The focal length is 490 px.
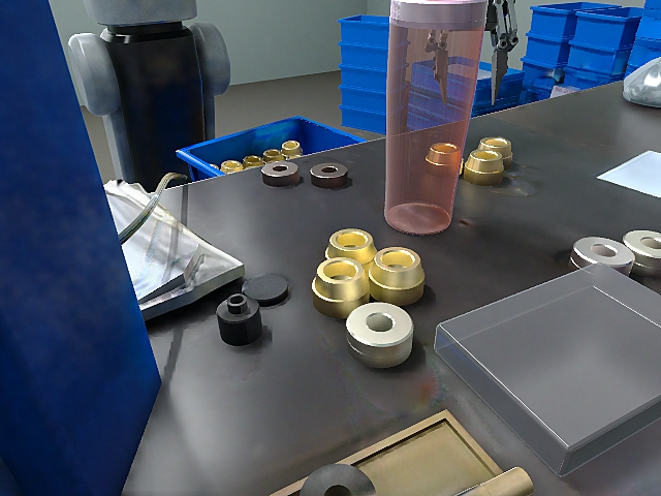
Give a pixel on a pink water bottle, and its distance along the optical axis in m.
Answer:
[422, 94], 0.358 m

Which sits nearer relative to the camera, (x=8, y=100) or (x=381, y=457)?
(x=8, y=100)

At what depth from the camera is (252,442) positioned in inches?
9.92

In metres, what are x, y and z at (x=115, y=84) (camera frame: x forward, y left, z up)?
(0.867, 0.382, 0.290)

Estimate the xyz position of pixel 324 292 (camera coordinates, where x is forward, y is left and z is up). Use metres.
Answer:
(0.330, 0.004, -0.030)

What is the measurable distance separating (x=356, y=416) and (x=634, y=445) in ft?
0.46

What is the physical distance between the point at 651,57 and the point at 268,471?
7.381 ft

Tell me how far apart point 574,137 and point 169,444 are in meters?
0.59

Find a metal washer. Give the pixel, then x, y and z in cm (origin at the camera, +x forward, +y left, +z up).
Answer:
(279, 171), at (53.8, 5.6, 8.5)

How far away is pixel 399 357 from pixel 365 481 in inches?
3.81

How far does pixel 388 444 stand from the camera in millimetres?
239

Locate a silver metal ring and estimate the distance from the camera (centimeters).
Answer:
[384, 330], 31.4 centimeters

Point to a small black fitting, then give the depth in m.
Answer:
[234,310], 0.307 m

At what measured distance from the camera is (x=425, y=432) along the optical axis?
24.9cm

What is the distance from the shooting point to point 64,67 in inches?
7.43

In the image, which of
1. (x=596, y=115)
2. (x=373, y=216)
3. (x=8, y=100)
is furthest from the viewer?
(x=596, y=115)

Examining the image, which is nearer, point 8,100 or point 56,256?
point 8,100

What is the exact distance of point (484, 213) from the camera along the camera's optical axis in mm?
458

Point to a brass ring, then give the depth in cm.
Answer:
(400, 288), 33.7 cm

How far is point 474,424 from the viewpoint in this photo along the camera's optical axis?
0.26 meters

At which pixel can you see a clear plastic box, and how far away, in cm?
(572, 384), 25.2 cm

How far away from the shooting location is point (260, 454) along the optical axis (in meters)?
0.25

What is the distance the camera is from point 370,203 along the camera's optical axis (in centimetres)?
48.1
